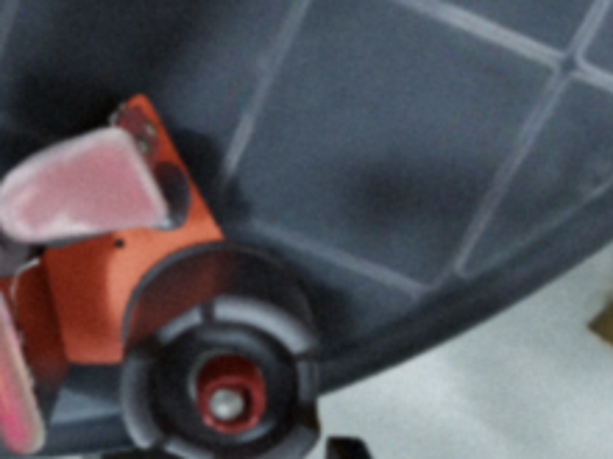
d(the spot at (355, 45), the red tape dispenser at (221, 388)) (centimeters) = 14
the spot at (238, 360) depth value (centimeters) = 25
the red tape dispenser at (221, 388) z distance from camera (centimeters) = 25
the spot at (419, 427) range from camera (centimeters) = 115
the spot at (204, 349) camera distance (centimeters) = 26
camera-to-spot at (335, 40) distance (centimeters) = 28
